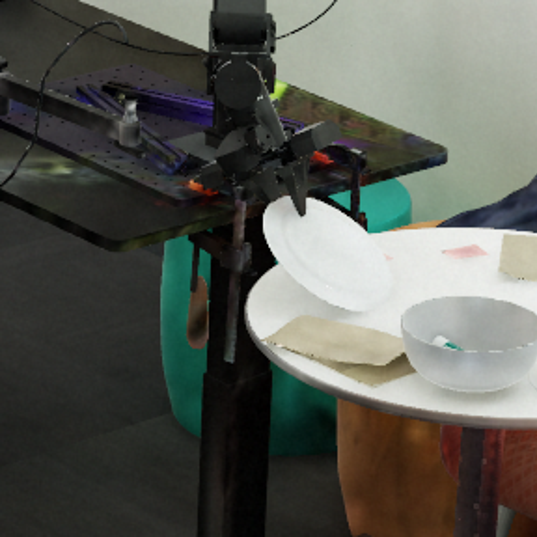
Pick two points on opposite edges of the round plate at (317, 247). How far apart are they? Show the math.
Physical size ~ 18.6 cm
Edges: (275, 201), (380, 306)
Apparent size = sqrt((380 - 275)**2 + (306 - 201)**2) = 148 px
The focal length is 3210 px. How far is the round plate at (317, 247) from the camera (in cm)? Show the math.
Distance from the camera = focal length * physical size / apparent size = 3210 * 18.6 / 148 = 403.4 cm
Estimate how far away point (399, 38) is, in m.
5.38
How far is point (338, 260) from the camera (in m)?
3.95
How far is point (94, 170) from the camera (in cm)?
422.6
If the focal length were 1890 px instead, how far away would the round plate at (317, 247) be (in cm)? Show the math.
Distance from the camera = focal length * physical size / apparent size = 1890 * 18.6 / 148 = 237.5 cm
